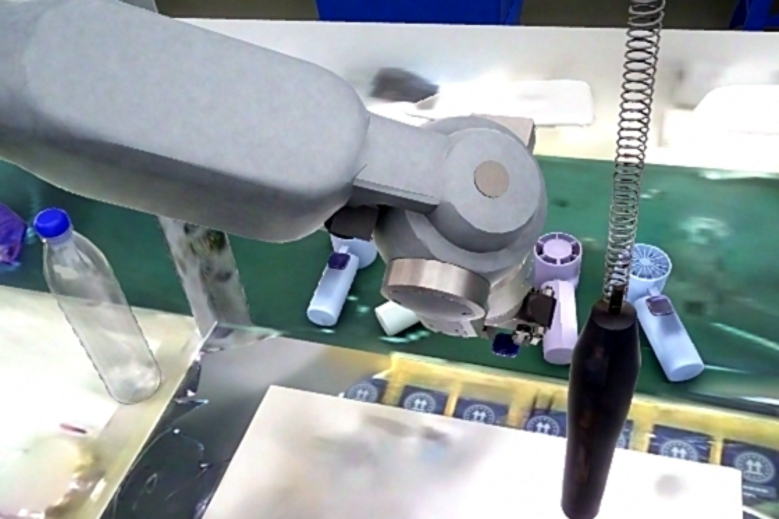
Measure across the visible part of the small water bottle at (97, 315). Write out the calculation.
True size ≈ 5.7 cm
Opposite edges: (72, 328), (126, 302)
Apparent size = √((126 - 72)² + (328 - 302)²) = 60 px
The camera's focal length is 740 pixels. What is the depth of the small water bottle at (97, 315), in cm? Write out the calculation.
Depth = focal length · true size / apparent size = 740 · 5.7 / 60 = 70.3 cm
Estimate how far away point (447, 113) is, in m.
1.12
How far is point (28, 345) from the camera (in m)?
0.90
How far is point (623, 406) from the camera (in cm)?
41.0
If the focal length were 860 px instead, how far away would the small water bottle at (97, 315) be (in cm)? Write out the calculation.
Depth = focal length · true size / apparent size = 860 · 5.7 / 60 = 81.7 cm
